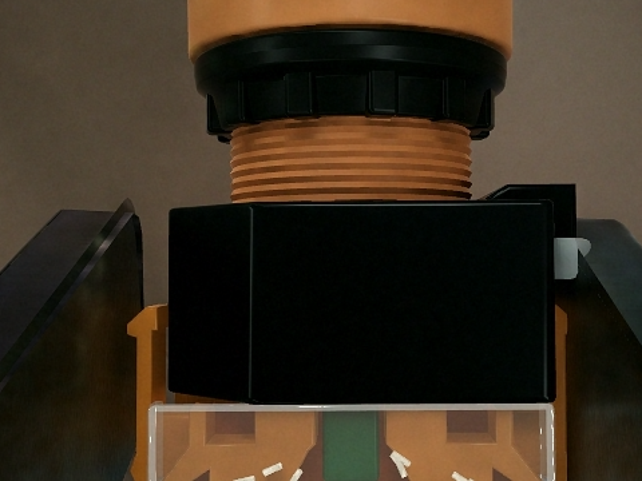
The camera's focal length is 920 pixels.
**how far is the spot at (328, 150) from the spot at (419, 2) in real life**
1.4 centimetres

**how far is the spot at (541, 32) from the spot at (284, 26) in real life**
13.0 centimetres

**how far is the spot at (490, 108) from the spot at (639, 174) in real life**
11.6 centimetres

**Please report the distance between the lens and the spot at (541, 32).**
18.9 centimetres

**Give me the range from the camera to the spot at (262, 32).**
7.4 centimetres

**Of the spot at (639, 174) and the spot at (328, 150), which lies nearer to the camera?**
the spot at (328, 150)

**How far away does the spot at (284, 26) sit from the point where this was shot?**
7.2 centimetres

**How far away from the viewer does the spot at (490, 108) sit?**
7.9 centimetres

